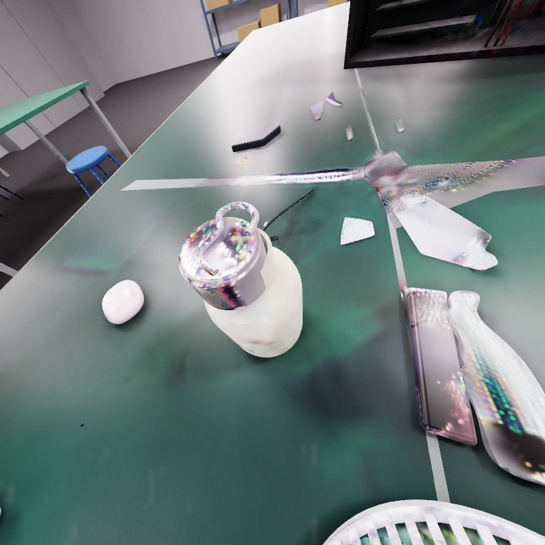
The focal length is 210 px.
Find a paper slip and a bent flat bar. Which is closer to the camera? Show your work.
Paper slip: pixel (366, 230), depth ≈ 25.4 cm
Bent flat bar: pixel (258, 138), depth ≈ 43.2 cm
Comparison: 25.4 < 43.2
Closer to the camera: paper slip
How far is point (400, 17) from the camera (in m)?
0.52
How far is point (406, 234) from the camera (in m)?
0.24
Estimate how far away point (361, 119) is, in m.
0.41
